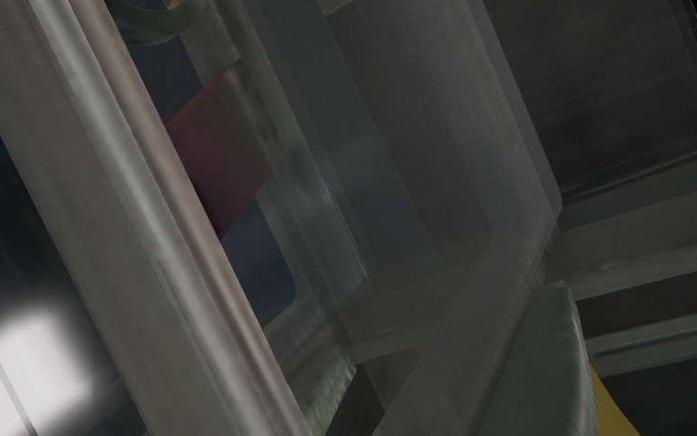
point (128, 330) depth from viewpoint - 72 millimeters
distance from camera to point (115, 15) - 154 millimeters
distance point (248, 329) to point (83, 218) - 21 millimeters
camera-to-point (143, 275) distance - 69 millimeters
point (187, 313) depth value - 69 millimeters
